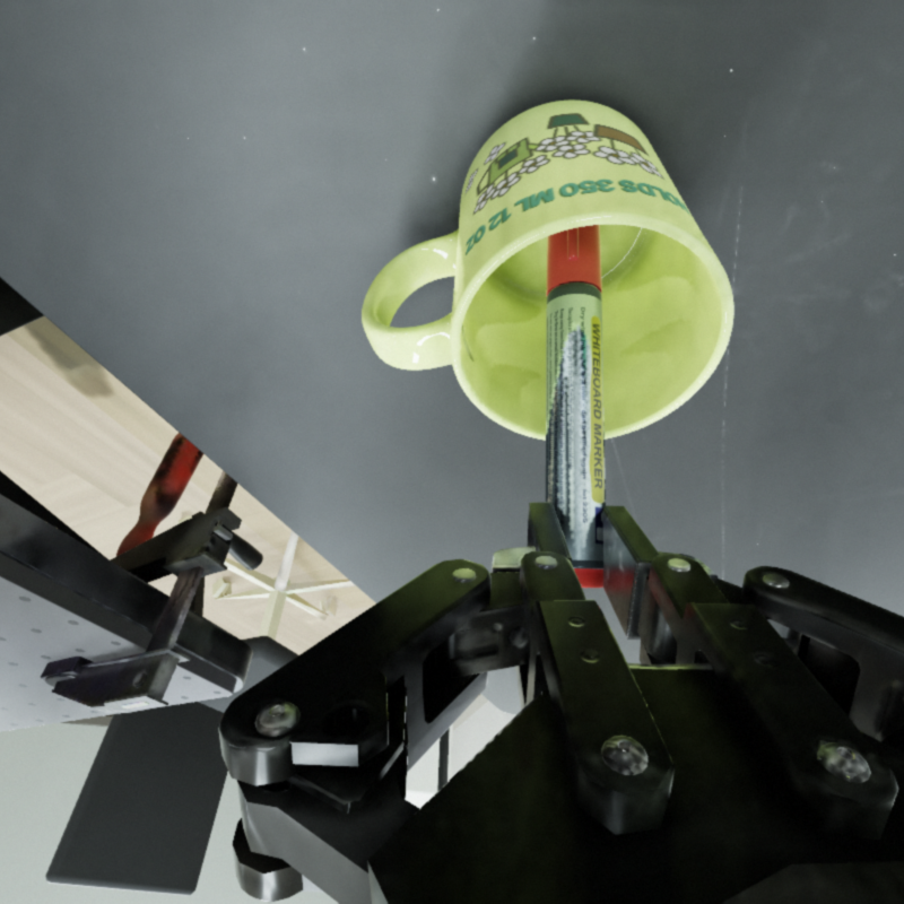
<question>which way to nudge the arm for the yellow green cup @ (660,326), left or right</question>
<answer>Right!</answer>
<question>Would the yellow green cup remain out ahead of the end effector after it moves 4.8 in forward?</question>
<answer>no</answer>
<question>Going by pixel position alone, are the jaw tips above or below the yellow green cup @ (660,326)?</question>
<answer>Below</answer>
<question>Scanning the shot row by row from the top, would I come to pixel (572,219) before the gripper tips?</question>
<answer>Yes</answer>
